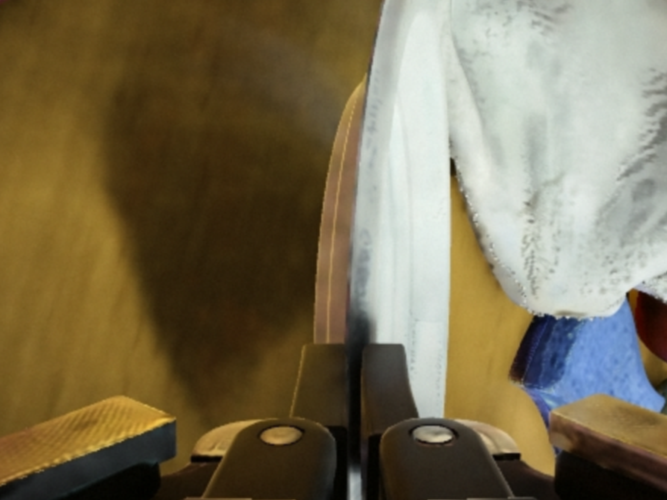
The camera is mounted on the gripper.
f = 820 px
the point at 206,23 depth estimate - 21 centimeters
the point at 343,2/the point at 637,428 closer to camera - The point at 637,428
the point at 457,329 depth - 31 centimeters
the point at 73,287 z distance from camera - 20 centimeters
